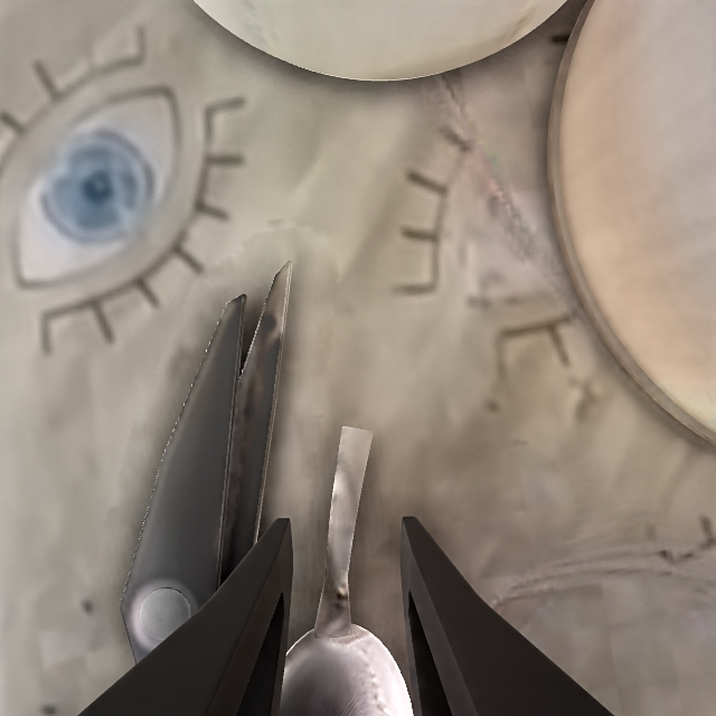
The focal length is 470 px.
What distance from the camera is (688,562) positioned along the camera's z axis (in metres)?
0.121

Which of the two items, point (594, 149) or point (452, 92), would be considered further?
point (452, 92)

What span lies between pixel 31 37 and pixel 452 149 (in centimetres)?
11.3

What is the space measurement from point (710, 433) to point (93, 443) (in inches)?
6.14

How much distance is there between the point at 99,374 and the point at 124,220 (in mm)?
40

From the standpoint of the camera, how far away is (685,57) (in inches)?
2.94

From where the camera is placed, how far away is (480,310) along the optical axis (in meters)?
0.122

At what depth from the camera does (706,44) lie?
70mm

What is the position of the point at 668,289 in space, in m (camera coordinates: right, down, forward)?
(0.061, -0.013, 0.093)

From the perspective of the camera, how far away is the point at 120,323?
12.1 centimetres

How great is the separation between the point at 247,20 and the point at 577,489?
13.7cm

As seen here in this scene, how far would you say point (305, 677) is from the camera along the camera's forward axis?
11.4 centimetres

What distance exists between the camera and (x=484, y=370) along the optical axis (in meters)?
0.122

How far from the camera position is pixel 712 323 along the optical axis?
0.285 feet

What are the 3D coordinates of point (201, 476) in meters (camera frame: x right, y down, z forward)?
(-0.037, 0.028, 0.113)
